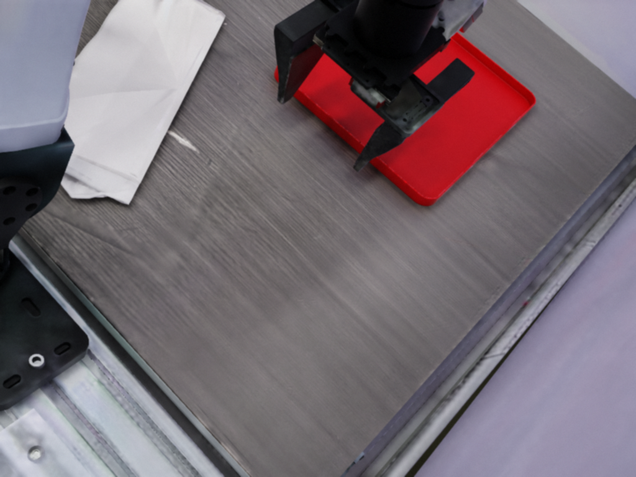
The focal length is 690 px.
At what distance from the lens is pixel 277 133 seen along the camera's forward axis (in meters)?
0.621

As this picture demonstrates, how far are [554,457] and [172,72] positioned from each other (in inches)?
17.64

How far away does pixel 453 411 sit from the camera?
1.888ft

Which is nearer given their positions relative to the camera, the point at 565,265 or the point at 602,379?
the point at 602,379

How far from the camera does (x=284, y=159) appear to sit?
0.606m

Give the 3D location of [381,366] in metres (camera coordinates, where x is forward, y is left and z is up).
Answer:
(0.521, -0.048, -0.097)

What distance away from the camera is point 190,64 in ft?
2.033

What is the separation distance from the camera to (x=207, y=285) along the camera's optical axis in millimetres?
509

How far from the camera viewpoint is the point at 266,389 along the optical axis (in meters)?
0.479

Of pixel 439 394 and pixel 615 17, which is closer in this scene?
pixel 439 394

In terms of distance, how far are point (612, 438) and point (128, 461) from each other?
284mm

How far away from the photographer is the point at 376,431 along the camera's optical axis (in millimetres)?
490

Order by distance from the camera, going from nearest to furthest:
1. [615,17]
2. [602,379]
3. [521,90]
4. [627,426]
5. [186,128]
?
[627,426] → [602,379] → [186,128] → [521,90] → [615,17]

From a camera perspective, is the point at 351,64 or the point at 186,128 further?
the point at 186,128

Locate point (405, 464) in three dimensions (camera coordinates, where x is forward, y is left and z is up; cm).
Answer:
(53.4, -6.7, -17.4)

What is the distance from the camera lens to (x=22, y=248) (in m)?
0.492

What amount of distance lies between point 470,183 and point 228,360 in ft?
1.038

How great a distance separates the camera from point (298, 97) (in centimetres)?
65.0

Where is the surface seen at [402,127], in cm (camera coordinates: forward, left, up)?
(52.1, -6.4, 8.4)

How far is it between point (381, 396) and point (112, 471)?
0.633ft

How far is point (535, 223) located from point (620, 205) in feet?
0.663

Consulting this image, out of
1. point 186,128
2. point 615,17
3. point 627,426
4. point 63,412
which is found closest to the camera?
point 627,426

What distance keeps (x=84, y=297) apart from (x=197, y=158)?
0.157 metres
